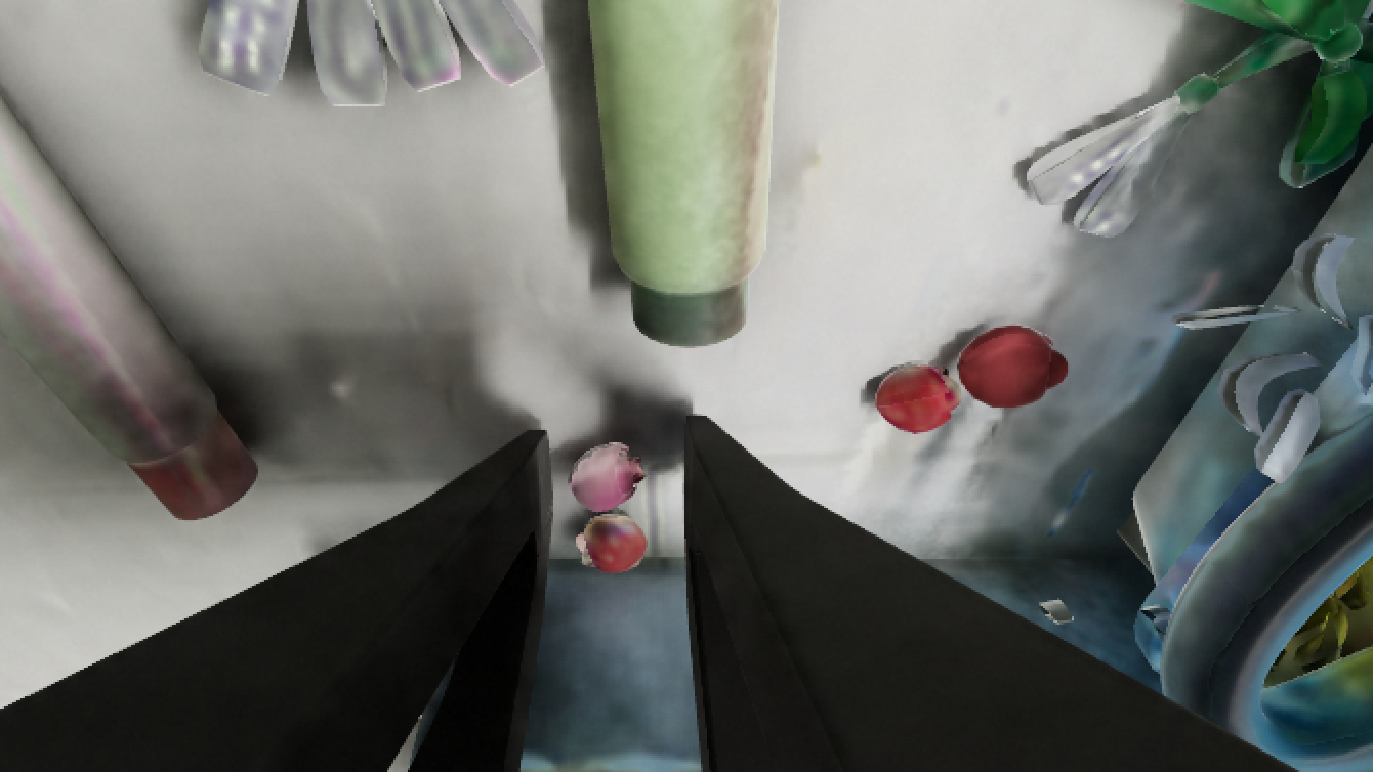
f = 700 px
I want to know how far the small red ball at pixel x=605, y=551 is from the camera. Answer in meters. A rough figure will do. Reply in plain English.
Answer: It's 0.11 meters away.
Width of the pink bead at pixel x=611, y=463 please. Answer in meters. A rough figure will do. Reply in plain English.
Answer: roughly 0.01 meters
